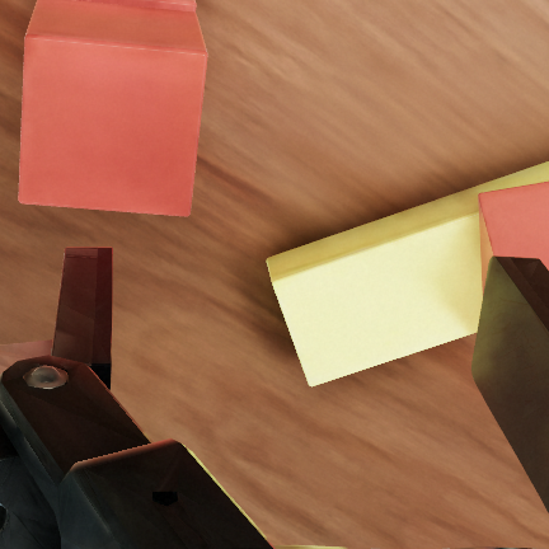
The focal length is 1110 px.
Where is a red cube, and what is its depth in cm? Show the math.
Pixel: (128, 65)
Edge pixels: (21, 99), (201, 114)
Size in pixels = sqrt((201 - 21)^2 + (114 - 99)^2) = 181 px
Physical size ≈ 2.9 cm
Distance from the camera = focal length * physical size / size in pixels = 1110 * 2.9 / 181 = 17.8 cm
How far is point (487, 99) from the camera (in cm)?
24.4
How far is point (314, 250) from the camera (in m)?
0.251
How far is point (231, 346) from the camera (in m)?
0.268
